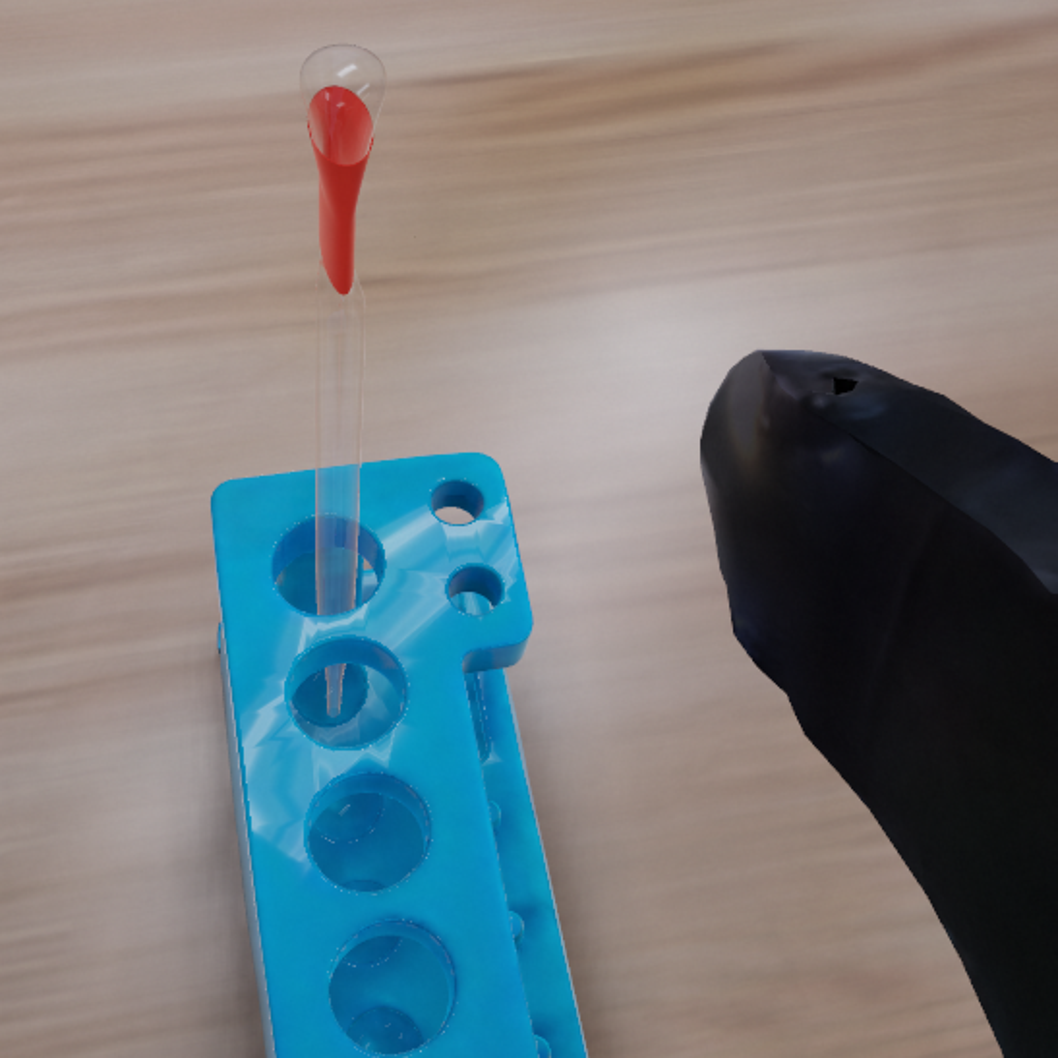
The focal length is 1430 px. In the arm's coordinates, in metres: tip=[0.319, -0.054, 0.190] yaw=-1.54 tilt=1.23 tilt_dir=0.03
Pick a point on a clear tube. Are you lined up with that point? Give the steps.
Clear tube: pixel (339, 88)
Where the gripper would land if lowered straight down: (316, 763)
Error right in the picture ≈ 0.004 m
Error up in the picture ≈ 0.048 m
Picture right, in the arm's axes = (cos(yaw), sin(yaw)) = (cos(-1.54), sin(-1.54)) = (0.031, -1.000)
Picture up, in the arm's axes = (-sin(yaw), cos(yaw)) = (1.000, 0.031)
Move = error right · picture right + error up · picture up = 0.004 · (0.031, -1.000) + 0.048 · (1.000, 0.031) = (0.048, -0.003) m
Target = tip + move = (0.319, -0.054) + (0.048, -0.003) = (0.367, -0.057) m
Distance to move = √(0.048² + (-0.003)²) = 0.048 m
Lined up (within 0.02 m)? 0.048 ≥ 0.02, so no
